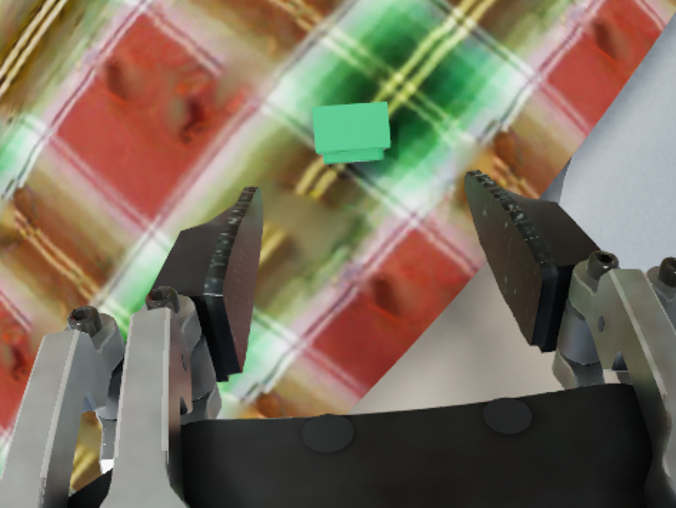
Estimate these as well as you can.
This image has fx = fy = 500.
The span of the green toy block at [348, 123] from edge to edge is 0.029 m.
The z-distance from the camera to the green toy block at [348, 123] is 0.187 m.
